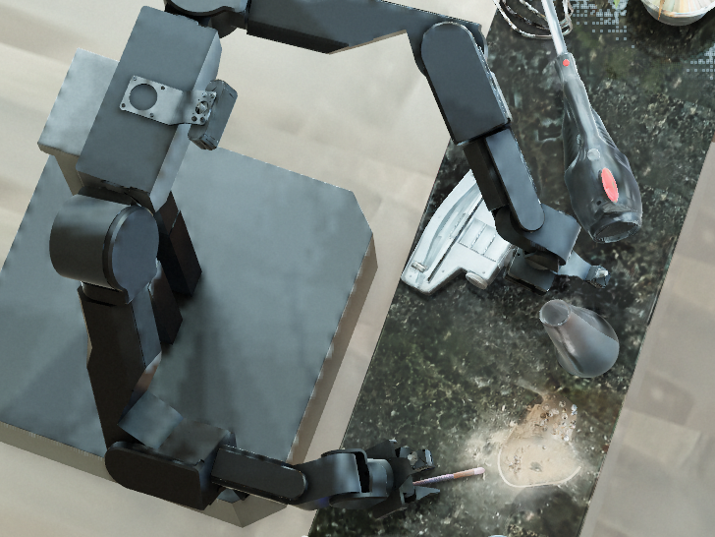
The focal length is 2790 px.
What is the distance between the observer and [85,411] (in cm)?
490.9

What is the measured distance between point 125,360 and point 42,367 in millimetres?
1019

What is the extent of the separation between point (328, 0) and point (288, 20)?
0.06m

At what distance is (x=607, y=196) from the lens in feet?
13.38

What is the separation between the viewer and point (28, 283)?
4.98 m

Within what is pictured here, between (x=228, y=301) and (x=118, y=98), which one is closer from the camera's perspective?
(x=118, y=98)

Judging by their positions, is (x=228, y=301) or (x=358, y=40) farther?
(x=228, y=301)

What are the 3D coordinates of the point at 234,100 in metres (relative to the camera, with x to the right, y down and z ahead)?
(-0.170, -0.231, 3.850)

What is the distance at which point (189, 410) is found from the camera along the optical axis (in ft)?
16.08

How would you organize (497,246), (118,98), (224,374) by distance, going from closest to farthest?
(118,98)
(497,246)
(224,374)

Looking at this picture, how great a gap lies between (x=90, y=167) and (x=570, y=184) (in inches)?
29.27

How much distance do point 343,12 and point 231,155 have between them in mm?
1139

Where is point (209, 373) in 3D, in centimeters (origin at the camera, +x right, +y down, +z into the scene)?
(-26.1, 18.4, 491.8)

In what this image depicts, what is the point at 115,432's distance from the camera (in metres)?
4.05

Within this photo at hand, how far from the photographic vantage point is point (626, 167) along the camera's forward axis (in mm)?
4133

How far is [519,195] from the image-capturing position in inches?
154.18

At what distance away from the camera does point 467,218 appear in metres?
4.17

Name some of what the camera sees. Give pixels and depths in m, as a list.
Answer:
- gray tapered cylinder (591, 353): 4.029 m
